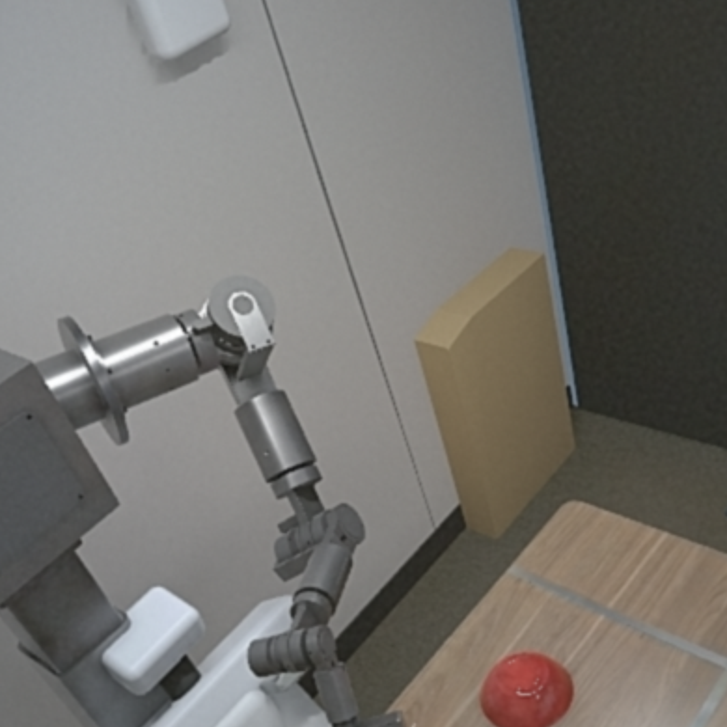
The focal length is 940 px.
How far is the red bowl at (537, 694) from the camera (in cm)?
157.0
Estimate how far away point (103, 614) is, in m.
1.601
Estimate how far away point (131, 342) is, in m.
1.493
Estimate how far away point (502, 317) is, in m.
2.743
